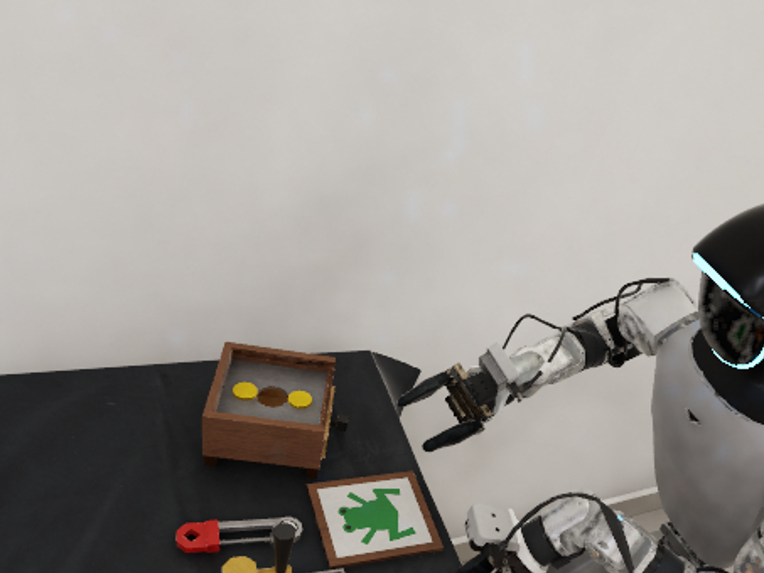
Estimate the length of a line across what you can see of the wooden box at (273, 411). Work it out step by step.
Actual span ≈ 18.0 cm
Edges: (206, 402), (347, 422)
Apparent span = sqrt((347 - 206)^2 + (422 - 402)^2) = 142 px
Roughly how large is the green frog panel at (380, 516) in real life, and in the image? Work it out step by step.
Actual span ≈ 14.3 cm
Edges: (317, 527), (428, 508)
Apparent span = sqrt((428 - 317)^2 + (527 - 508)^2) = 113 px
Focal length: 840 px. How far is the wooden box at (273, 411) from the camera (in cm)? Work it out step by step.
Distance from the camera = focal length * actual span / apparent span = 840 * 18.0 / 142 = 106.5 cm
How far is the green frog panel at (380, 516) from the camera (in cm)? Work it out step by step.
Distance from the camera = focal length * actual span / apparent span = 840 * 14.3 / 113 = 106.3 cm
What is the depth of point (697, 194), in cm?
147.0
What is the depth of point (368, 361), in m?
1.271
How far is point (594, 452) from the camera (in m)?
1.918
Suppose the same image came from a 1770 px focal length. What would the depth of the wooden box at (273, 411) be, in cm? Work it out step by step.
Distance from the camera = focal length * actual span / apparent span = 1770 * 18.0 / 142 = 224.4 cm
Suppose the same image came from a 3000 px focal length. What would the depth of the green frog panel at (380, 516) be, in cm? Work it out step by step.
Distance from the camera = focal length * actual span / apparent span = 3000 * 14.3 / 113 = 379.6 cm
